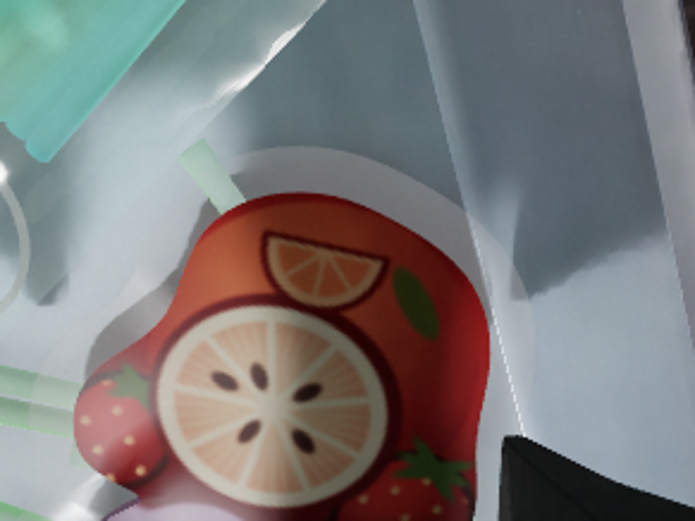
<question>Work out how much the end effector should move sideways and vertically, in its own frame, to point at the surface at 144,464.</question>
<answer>Left 1.6 centimeters and down 1.1 centimeters.</answer>
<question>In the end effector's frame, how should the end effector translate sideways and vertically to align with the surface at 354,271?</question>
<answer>Right 1.4 centimeters and up 1.9 centimeters.</answer>
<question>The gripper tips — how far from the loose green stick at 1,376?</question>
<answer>4.5 centimeters.</answer>
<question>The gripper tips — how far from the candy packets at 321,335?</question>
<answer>2.8 centimeters.</answer>
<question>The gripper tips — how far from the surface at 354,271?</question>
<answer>3.5 centimeters.</answer>
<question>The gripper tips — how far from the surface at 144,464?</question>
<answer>3.0 centimeters.</answer>
